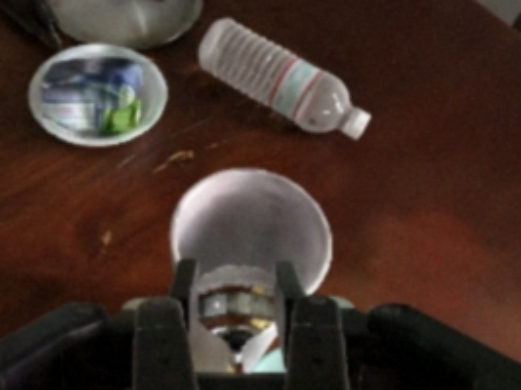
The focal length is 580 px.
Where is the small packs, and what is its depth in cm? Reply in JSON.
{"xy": [75, 94], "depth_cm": 54.3}
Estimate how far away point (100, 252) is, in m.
0.53
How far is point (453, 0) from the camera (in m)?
0.80
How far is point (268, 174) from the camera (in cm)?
35.3
